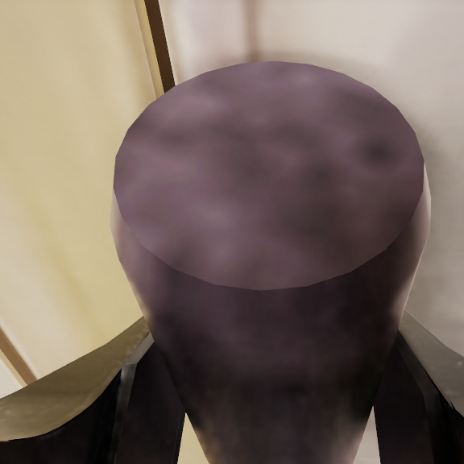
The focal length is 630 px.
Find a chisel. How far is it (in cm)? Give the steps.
Location: (293, 316)
Endpoints: (120, 262), (419, 262)
Apparent size = 419 - 120 = 299 px
Real size ~ 3.8 cm
Distance from the camera = focal length * real size / apparent size = 630 * 3.8 / 299 = 8.0 cm
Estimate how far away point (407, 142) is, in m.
0.085
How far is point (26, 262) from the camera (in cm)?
16.9
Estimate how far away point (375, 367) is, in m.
0.101
